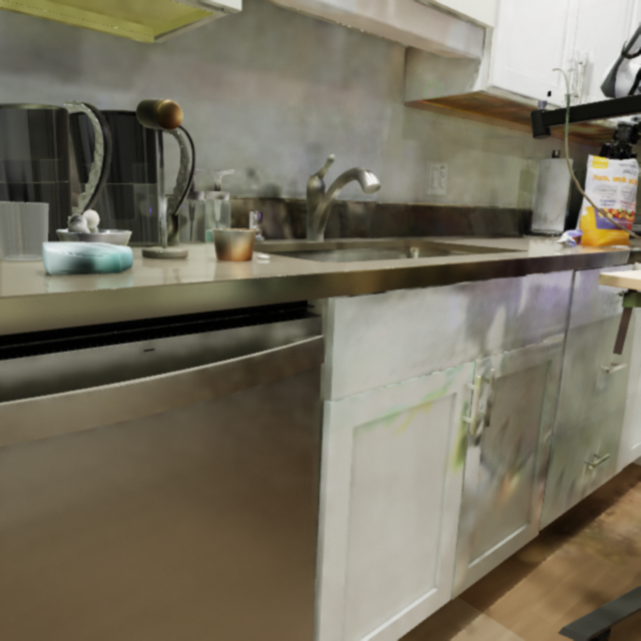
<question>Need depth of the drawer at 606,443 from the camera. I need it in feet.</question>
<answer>About 5.9 feet</answer>
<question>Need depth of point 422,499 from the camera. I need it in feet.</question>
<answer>About 3.8 feet</answer>
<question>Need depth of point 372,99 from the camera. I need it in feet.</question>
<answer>About 5.5 feet</answer>
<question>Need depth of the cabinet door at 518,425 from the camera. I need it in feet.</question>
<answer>About 4.5 feet</answer>
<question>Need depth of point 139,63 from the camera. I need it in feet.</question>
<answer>About 4.0 feet</answer>
